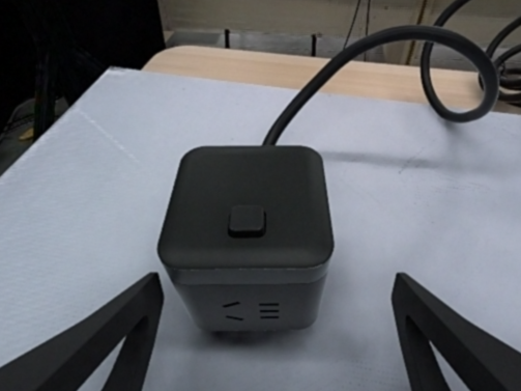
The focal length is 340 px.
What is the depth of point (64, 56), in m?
1.05
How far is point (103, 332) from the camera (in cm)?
8.7
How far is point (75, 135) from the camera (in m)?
0.24
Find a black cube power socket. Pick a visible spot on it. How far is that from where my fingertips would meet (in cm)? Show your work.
Where the fingertips would meet: pixel (277, 284), depth ≈ 12.6 cm
Black cube power socket: pixel (216, 225), depth ≈ 11.8 cm
Forward = object depth − fingertip depth = 11.8 − 12.6 = -0.8 cm
Right of the fingertips ≈ -2.1 cm
Down from the fingertips ≈ -2.3 cm
Distance = √(forward² + right² + down²) = √((-0.8)² + (-2.1)² + (-2.3)²) = 3.2 cm
